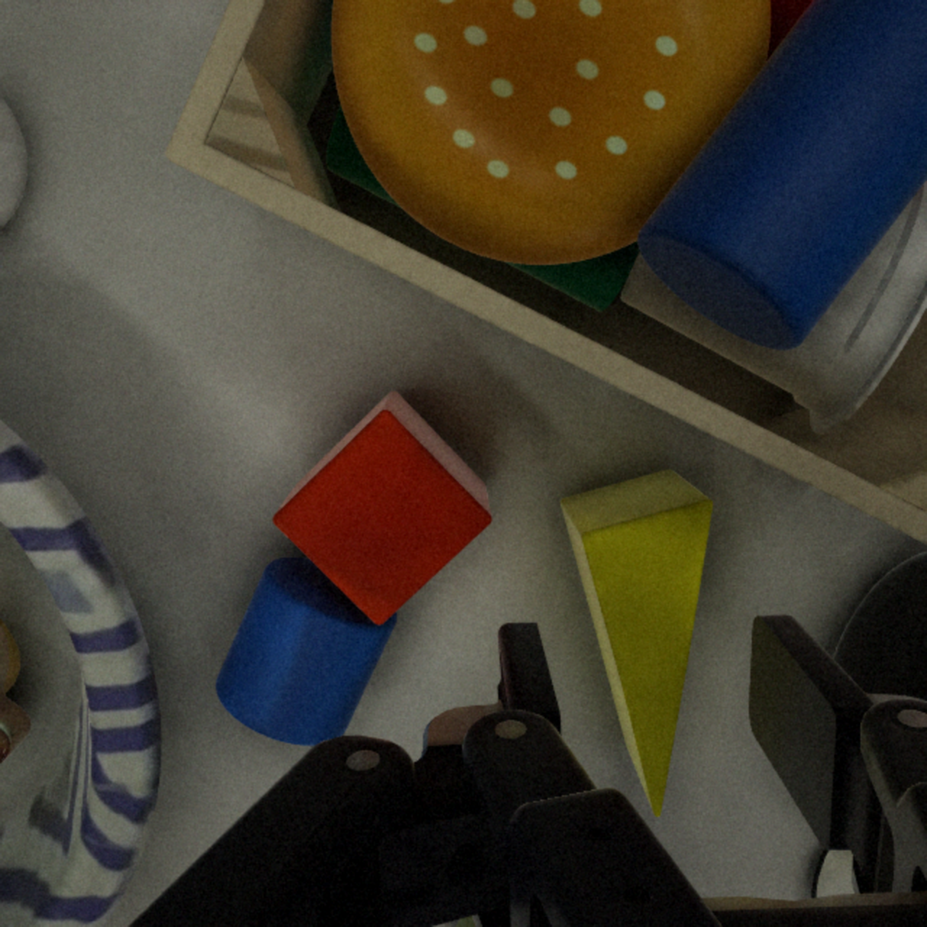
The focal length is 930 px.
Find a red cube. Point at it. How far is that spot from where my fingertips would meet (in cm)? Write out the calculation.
Where the fingertips would meet: pixel (641, 664), depth ≈ 16.5 cm
Red cube: pixel (361, 520), depth ≈ 17.0 cm
Forward = object depth - fingertip depth = 17.0 - 16.5 = 0.5 cm
Right of the fingertips ≈ -5.0 cm
Down from the fingertips ≈ -2.5 cm
Straight-line distance = √(forward² + right² + down²) = √(0.5² + (-5.0)² + (-2.5)²) = 5.6 cm
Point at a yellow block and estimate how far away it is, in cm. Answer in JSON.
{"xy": [643, 578], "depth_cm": 17.3}
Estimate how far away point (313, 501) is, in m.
0.170
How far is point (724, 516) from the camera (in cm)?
20.3
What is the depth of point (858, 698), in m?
0.129
